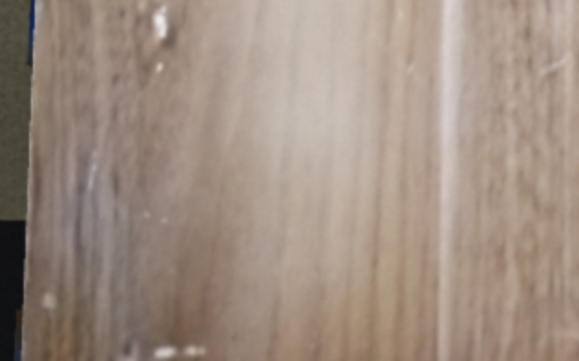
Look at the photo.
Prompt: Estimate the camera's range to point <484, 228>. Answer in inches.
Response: 5.3 in

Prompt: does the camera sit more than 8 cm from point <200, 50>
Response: yes

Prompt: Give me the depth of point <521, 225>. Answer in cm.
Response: 13.4 cm

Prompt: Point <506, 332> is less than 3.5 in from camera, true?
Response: no

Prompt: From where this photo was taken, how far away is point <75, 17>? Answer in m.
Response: 0.152 m

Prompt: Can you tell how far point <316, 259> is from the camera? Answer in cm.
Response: 14.0 cm

